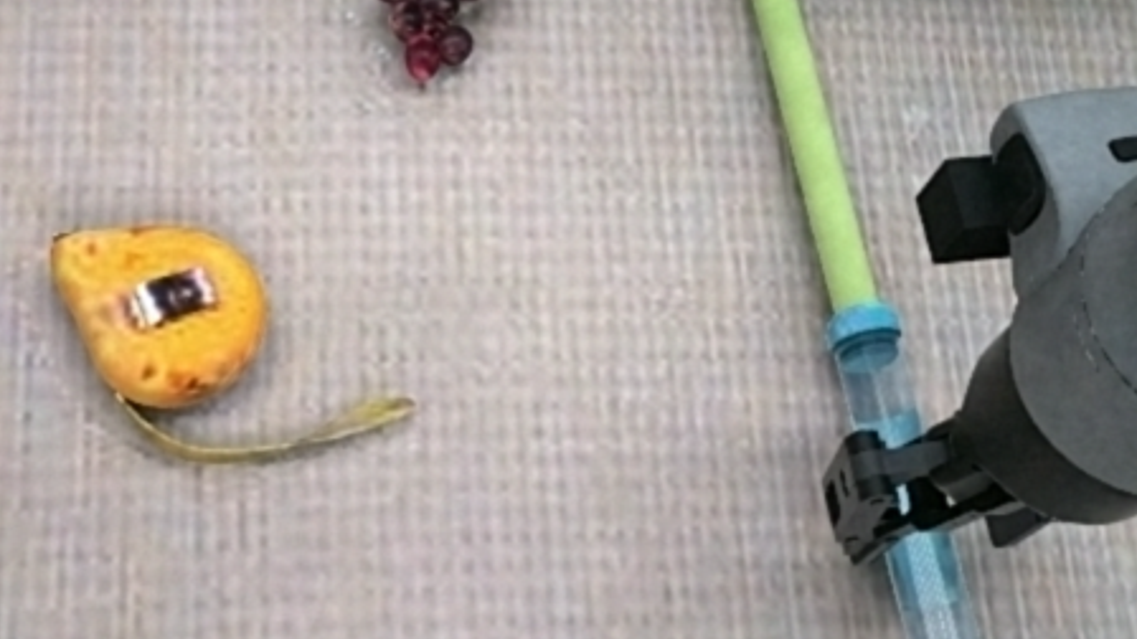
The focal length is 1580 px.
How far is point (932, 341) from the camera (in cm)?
70.1
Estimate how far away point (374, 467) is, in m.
0.662
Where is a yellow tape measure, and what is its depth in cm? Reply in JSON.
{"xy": [171, 308], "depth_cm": 63.5}
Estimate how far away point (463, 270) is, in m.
0.693
